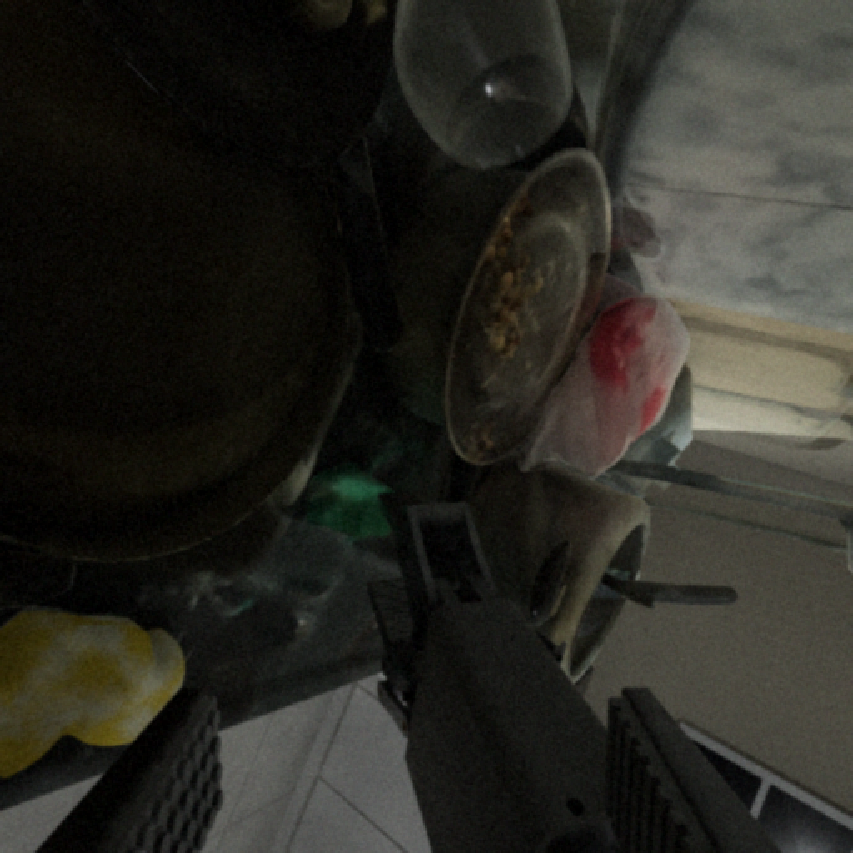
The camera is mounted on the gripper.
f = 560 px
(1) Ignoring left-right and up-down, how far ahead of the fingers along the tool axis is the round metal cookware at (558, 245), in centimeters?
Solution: 29.9 cm
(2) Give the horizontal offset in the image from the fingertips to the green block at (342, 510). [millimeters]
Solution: 52 mm to the left
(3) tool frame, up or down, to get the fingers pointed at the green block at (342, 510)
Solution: down
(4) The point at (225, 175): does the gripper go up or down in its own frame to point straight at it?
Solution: up
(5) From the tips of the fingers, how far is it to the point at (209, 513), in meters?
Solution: 0.183 m
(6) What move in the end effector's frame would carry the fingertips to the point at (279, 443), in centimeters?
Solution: 7.6 cm to the left, 2.5 cm up, 19.1 cm forward
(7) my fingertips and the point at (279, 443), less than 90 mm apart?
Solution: nope
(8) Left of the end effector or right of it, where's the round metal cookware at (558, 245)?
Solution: right
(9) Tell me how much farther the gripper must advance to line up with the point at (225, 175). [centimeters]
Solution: 13.8 cm
